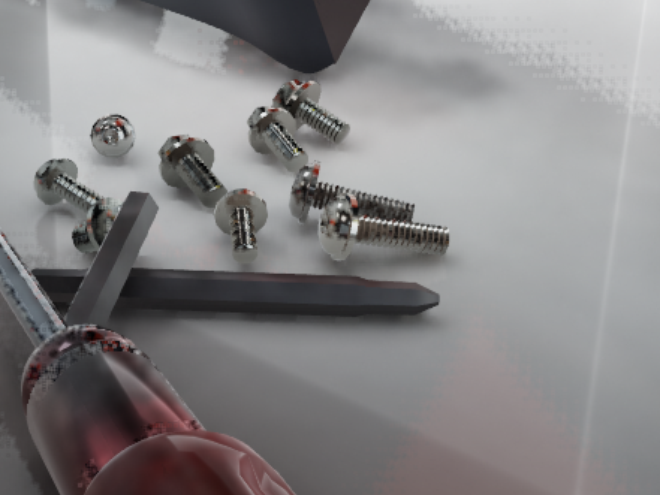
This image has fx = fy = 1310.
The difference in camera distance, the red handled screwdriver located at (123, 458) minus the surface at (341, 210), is -103 millimeters.
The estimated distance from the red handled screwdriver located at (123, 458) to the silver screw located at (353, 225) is 108 millimeters.
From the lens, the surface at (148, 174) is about 288 millimeters away.
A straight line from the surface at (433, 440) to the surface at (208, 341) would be 45 millimeters long.
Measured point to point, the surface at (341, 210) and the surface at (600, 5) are 259 millimeters apart.
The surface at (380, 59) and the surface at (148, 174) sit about 121 millimeters from each other.
